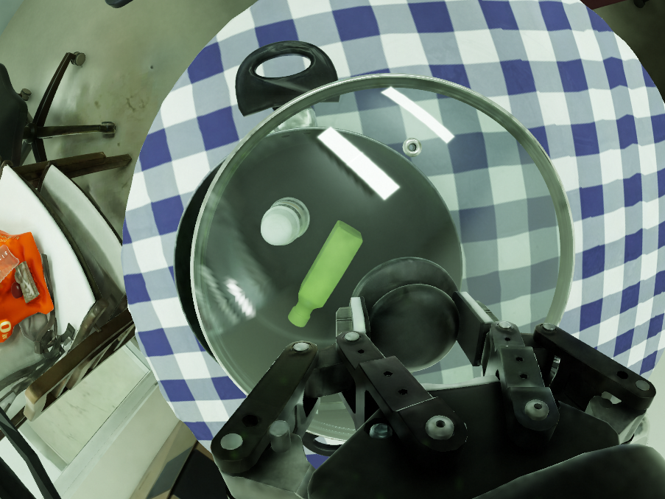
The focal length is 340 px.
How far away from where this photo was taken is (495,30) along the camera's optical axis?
298 mm

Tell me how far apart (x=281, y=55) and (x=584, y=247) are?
1.358ft

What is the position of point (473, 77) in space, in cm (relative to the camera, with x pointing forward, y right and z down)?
(31.5, 15.7, -18.8)

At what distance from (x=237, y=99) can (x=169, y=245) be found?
21.6cm

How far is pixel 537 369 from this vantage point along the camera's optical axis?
8.4cm

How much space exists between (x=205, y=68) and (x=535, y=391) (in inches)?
15.71

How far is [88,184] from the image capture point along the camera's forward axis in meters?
1.107

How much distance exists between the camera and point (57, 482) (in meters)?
0.572

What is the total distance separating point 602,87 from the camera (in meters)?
0.302

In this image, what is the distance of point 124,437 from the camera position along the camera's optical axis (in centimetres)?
82.6

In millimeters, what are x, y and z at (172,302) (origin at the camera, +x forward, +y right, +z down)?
(391, -202, 68)

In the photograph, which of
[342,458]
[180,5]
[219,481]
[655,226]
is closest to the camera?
[342,458]

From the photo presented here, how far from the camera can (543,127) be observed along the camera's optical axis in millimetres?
323

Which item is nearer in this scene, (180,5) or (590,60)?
(590,60)

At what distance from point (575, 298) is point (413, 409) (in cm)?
43.0

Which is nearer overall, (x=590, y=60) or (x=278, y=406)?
(x=278, y=406)

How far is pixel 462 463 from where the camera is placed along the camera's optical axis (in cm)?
6.3
